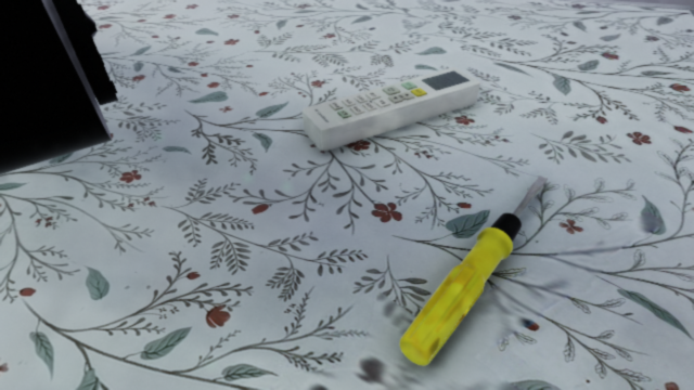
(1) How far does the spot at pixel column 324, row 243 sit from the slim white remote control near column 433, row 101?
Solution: Close to 15.8 cm.
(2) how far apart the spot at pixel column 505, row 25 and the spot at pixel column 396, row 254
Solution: It's about 37.6 cm.
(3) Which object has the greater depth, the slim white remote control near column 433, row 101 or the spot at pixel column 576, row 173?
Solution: Looks like the slim white remote control near column 433, row 101.
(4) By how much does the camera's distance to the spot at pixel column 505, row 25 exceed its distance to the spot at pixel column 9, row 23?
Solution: Around 42.1 cm, I think.
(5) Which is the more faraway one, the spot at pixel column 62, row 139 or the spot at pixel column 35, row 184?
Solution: The spot at pixel column 35, row 184 is further away.
